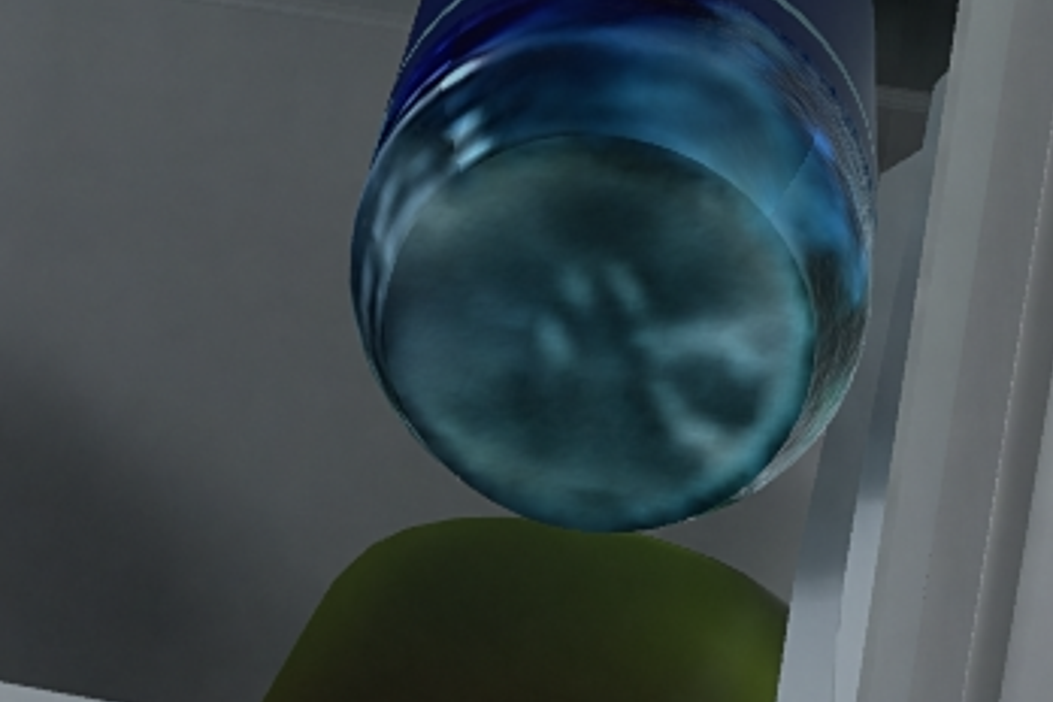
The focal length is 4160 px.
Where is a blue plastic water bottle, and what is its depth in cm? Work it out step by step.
Location: (655, 228)
Endpoints: (375, 141), (877, 175)
Span in pixels = sqrt((877 - 375)^2 + (175 - 141)^2) = 503 px
Physical span: about 7.0 cm
Depth = focal length * physical span / span in pixels = 4160 * 7.0 / 503 = 57.9 cm
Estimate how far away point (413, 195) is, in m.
0.55
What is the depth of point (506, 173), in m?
0.54
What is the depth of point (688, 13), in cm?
56.2
